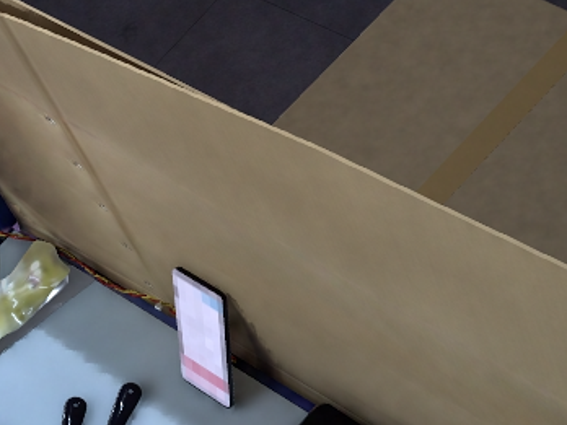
For my depth test, please say which of the standing phone at (x=199, y=367) and the spot at pixel (x=292, y=33) is the farther object.
Answer: the spot at pixel (x=292, y=33)
Going by depth from the camera, is the cardboard wall at (x=90, y=157) the nearer one relative to the spot at pixel (x=233, y=152)? (Y/N)
Answer: N
The spot at pixel (x=269, y=36) nearer to the lens than the spot at pixel (x=279, y=313)? (Y/N)
Answer: N
Work out how far the spot at pixel (x=531, y=87) is from the camera's viewpoint. Measure in m.
Answer: 2.55 metres
Depth reading at the spot at pixel (x=33, y=381), in m?
Answer: 2.08 metres
